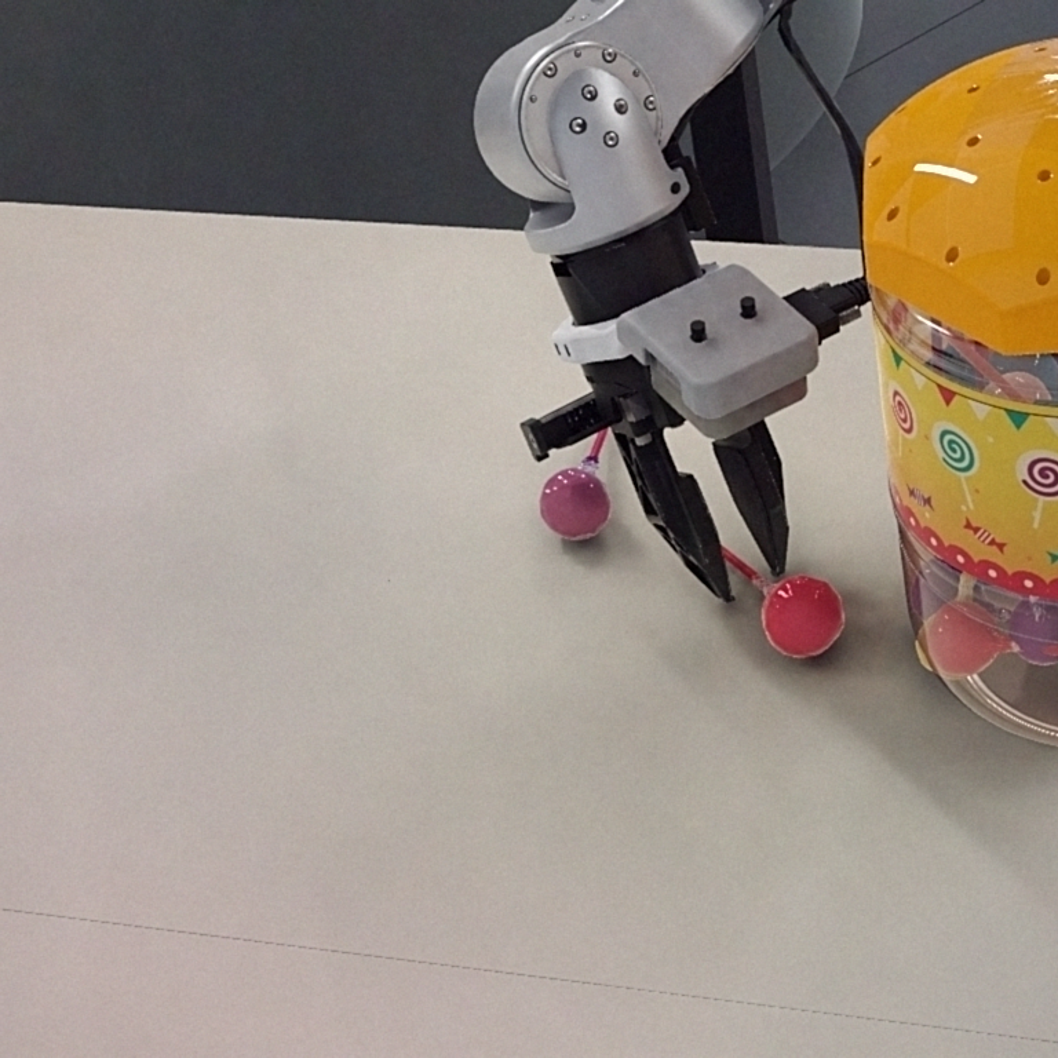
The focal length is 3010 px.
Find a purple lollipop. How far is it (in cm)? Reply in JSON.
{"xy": [584, 496], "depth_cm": 112.0}
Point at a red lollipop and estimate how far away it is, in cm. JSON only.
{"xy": [798, 612], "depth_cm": 105.3}
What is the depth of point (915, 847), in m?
0.991
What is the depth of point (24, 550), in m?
1.172
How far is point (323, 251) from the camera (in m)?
1.311
